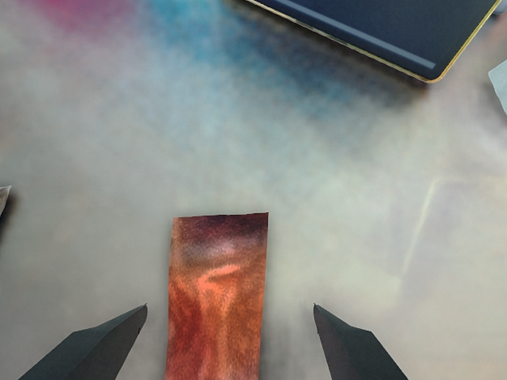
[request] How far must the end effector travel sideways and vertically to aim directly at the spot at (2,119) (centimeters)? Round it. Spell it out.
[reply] Left by nineteen centimetres, up by eleven centimetres
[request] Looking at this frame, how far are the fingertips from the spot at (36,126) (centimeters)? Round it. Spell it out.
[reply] Twenty-one centimetres
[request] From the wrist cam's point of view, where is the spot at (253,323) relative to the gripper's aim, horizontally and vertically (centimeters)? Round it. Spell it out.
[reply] Right by one centimetre, down by two centimetres
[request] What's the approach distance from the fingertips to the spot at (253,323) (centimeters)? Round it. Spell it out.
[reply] One centimetre
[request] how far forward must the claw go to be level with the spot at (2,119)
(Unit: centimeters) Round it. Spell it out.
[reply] Nine centimetres
